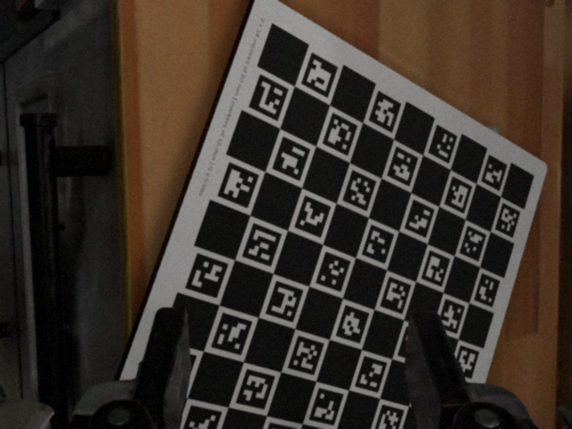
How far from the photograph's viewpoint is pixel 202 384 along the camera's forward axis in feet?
0.917

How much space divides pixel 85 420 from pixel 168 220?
14.5cm

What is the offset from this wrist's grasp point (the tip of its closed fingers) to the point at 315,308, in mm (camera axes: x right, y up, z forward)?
(10, -11, 125)

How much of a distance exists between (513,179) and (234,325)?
180 millimetres

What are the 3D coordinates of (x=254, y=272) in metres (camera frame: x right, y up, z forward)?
(-0.014, -0.025, 0.289)

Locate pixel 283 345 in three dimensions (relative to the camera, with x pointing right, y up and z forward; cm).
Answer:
(-0.1, -5.8, 29.9)

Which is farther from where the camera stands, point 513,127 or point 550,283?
point 550,283

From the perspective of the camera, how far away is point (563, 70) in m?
0.397

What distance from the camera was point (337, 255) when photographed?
1.018ft

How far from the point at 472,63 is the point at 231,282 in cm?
18.1

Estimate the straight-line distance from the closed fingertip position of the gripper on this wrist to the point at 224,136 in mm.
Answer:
119

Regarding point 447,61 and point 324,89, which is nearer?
point 324,89

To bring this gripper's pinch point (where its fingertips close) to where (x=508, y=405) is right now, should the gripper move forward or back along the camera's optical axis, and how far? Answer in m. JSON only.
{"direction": "back", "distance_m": 0.039}

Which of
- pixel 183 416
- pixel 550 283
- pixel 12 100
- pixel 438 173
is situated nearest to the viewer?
pixel 183 416

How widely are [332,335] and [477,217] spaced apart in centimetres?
10.6

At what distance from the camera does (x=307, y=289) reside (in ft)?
0.994

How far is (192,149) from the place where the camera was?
28.0 cm

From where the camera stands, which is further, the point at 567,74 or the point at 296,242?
the point at 567,74

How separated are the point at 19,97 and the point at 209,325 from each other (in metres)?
0.295

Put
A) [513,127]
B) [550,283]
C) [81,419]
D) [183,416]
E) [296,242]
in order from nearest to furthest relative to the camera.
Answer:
[81,419]
[183,416]
[296,242]
[513,127]
[550,283]

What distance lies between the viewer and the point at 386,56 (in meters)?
0.329

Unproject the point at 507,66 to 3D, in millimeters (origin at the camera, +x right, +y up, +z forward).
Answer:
(123, 82, 372)

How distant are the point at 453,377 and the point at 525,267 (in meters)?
0.268

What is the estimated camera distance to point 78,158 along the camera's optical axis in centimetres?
31.0

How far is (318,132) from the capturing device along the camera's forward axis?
0.301 metres

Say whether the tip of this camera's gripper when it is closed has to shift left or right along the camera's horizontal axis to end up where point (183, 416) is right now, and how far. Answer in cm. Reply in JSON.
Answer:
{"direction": "left", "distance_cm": 4.5}

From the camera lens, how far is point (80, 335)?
1.287 feet
